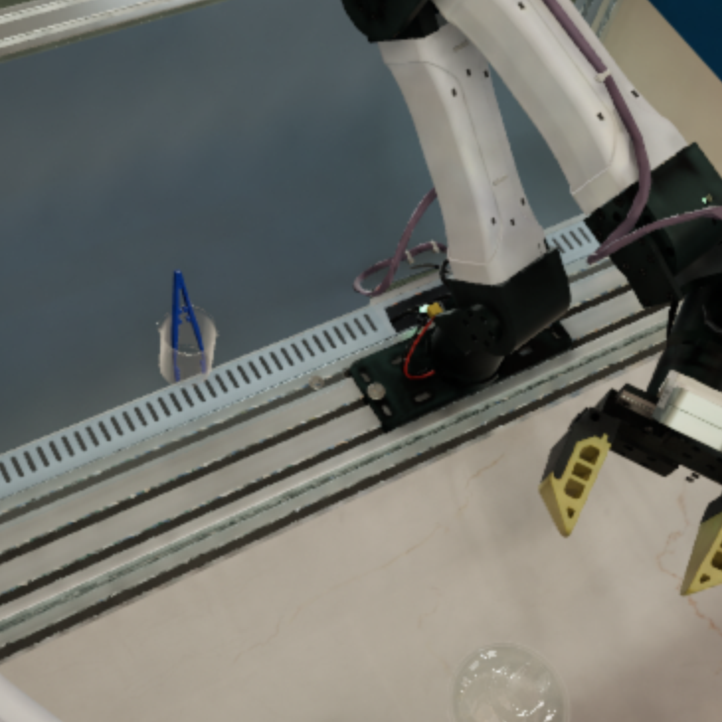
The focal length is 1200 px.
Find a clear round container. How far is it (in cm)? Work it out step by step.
Pixel: (503, 681)
Edges: (447, 705), (569, 705)
Size in the image = 569 - 447 = 122 px
True size ≈ 8.7 cm
Depth = focal length · true size / size in the image = 1200 · 8.7 / 122 = 85.6 cm
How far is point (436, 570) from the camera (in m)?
0.942
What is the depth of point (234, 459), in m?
0.974
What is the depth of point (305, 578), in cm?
92.3
